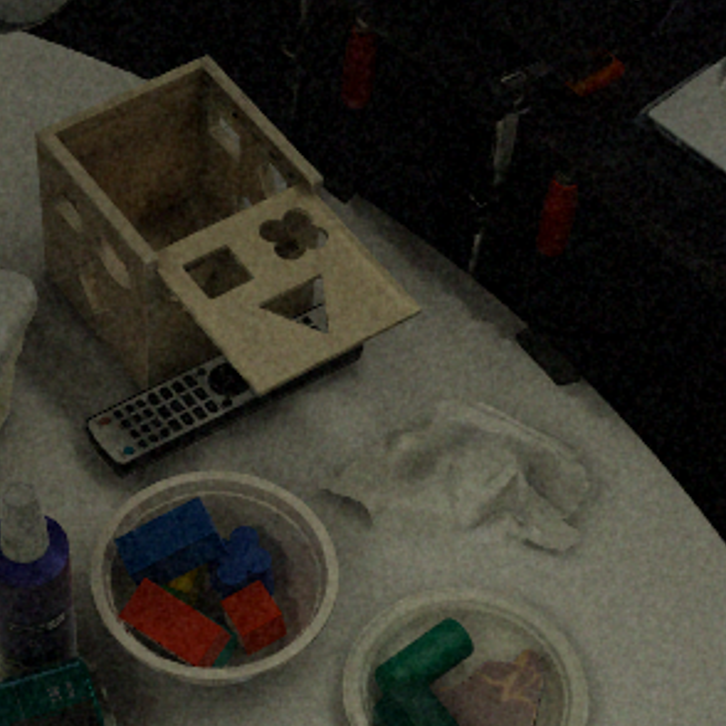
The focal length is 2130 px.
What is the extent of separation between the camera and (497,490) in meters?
1.413

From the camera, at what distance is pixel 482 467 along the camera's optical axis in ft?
4.657

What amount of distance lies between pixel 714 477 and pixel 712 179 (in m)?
1.008

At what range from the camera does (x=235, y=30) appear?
2.798m

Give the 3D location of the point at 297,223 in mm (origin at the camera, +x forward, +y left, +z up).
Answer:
(1435, 44, 94)

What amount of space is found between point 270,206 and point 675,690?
0.409 metres

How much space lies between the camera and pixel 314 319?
4.913 feet

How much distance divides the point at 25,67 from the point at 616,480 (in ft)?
1.885

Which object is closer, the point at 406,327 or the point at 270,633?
the point at 270,633

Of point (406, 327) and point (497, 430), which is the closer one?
point (497, 430)

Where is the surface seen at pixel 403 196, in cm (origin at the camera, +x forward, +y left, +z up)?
(263.4, -5.0, 20.5)

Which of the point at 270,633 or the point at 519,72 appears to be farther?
the point at 519,72

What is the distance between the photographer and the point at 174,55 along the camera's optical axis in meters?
2.762

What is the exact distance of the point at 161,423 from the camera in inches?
56.29

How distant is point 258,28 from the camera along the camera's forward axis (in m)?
2.803

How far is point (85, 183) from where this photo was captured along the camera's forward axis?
1.399 meters

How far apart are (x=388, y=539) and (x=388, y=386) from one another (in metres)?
0.129

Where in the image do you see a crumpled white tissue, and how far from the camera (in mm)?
(445, 480), 1426 mm

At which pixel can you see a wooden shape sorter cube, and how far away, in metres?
[114,223], 1.379 metres
